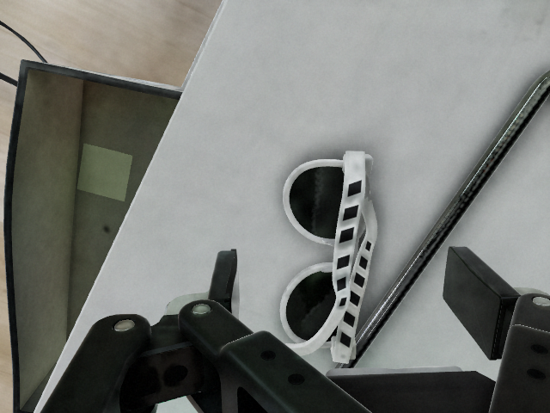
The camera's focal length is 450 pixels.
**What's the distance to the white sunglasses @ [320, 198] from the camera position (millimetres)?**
~243 mm

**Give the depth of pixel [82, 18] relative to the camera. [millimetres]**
~770 mm

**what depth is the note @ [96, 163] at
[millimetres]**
~444 mm

